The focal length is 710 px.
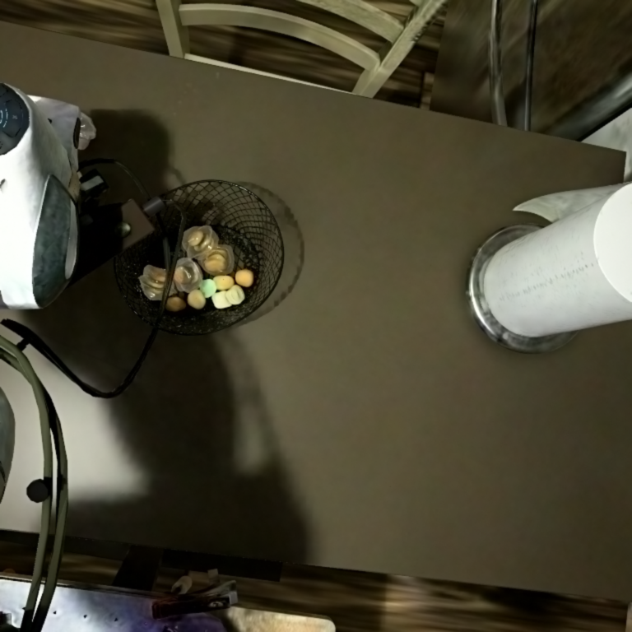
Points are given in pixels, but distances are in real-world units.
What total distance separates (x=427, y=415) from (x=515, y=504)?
0.560 ft

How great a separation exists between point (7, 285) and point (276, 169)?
473 millimetres

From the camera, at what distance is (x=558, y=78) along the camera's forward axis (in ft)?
3.901

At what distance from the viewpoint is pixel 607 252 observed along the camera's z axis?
2.277ft

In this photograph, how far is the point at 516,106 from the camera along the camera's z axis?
1346 millimetres

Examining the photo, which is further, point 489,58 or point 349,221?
point 489,58

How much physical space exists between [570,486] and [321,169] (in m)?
0.555

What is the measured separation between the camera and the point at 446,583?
6.092 feet

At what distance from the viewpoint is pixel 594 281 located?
71.1 cm

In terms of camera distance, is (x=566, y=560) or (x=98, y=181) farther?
(x=566, y=560)

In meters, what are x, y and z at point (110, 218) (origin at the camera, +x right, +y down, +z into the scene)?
(-0.207, -0.098, 0.718)

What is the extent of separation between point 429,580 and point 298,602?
0.345 m

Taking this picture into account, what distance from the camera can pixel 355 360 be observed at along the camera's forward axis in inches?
37.58

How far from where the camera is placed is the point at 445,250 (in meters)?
0.993

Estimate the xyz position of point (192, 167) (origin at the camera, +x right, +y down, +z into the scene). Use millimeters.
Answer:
(-165, -198, 950)

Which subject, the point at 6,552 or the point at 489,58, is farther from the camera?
the point at 6,552

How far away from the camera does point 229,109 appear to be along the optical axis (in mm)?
968
